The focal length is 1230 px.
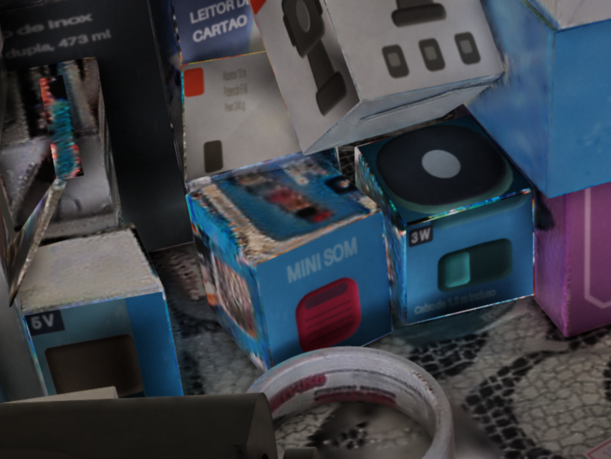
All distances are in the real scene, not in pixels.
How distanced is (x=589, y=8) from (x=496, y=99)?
10.0 cm

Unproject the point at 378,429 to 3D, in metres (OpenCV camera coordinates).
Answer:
(0.035, 0.095, 0.583)

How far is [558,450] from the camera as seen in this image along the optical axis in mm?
564

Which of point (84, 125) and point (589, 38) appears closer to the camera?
point (589, 38)

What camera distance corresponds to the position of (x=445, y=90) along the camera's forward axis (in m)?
0.558

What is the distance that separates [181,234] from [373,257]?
0.154m

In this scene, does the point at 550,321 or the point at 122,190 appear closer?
the point at 550,321

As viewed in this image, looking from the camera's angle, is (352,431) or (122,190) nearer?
(352,431)

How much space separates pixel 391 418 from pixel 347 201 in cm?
10.6

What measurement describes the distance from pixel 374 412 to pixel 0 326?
18.3 centimetres

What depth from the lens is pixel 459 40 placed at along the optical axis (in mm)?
559

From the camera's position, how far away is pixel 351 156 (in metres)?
0.785

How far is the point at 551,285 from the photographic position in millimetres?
620

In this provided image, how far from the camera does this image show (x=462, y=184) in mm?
601

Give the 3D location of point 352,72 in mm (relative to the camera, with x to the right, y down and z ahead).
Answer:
(20, -69, 539)

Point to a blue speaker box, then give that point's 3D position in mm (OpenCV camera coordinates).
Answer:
[433, 180], at (63, -24, 606)

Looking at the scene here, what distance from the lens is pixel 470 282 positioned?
61.6cm

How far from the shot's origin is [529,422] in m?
0.580
